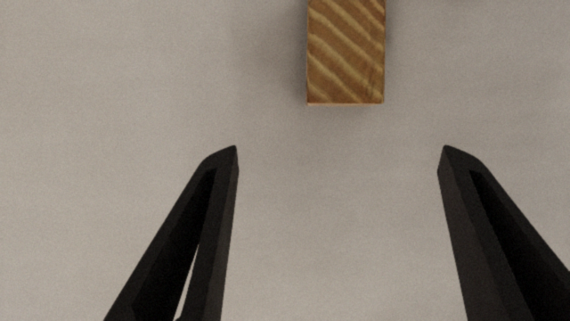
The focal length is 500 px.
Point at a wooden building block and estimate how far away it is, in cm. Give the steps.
Position in the image: (360, 37)
Edges: (306, 52), (384, 53)
Size in pixels = √((384 − 306)² + (53 − 52)²) = 78 px
Physical size ≈ 2.4 cm
Distance from the camera = focal length × physical size ÷ size in pixels = 500 × 2.4 ÷ 78 = 15.4 cm
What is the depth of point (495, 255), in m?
0.089
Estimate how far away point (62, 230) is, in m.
0.274
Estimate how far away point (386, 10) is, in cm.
16.0
